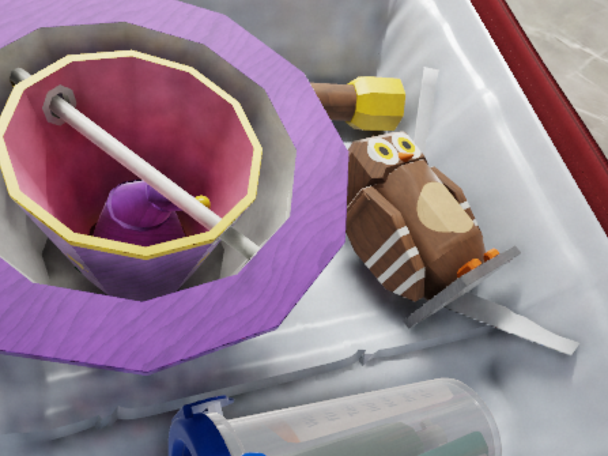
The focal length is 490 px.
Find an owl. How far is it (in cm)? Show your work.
Location: (382, 226)
Endpoints: (359, 140), (465, 292)
Span in the image = sqrt((465 - 359)^2 + (292 - 140)^2) = 185 px
Actual span ≈ 10.6 cm
Depth = focal length * actual span / span in the image = 490 * 10.6 / 185 = 28.1 cm
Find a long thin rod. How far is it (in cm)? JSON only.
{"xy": [97, 135], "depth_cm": 18.7}
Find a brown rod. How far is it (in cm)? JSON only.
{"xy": [359, 101], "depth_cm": 34.5}
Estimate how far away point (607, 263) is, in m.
0.268
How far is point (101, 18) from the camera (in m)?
0.200
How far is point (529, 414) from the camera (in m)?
0.299
